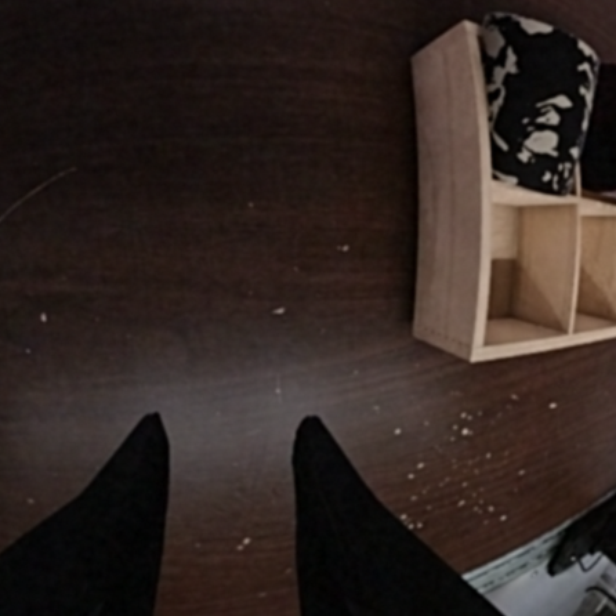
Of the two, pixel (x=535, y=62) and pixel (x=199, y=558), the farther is pixel (x=199, y=558).
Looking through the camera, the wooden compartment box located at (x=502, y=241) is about 23.5 cm away.
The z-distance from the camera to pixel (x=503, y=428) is 29.0 cm.
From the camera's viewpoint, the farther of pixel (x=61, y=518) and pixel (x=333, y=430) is pixel (x=333, y=430).
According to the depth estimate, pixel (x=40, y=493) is 19.3 cm from the camera.
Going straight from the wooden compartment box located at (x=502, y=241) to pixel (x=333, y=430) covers 15.5 cm.
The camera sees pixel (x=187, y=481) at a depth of 21.9 cm.
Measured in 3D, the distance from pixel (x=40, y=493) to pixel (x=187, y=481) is 9.4 cm.
